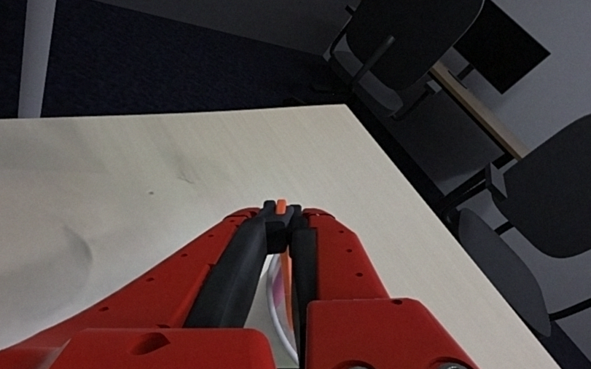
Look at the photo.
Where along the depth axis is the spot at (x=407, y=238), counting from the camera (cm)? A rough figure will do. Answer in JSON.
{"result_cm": 39}
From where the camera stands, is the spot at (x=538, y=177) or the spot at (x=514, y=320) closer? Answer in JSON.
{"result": "spot at (x=514, y=320)"}
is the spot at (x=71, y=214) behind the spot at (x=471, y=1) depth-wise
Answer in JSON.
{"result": false}
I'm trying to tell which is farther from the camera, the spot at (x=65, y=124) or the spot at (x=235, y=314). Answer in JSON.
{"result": "spot at (x=65, y=124)"}
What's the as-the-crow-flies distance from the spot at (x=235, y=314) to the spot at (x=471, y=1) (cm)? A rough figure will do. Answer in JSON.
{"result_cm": 153}
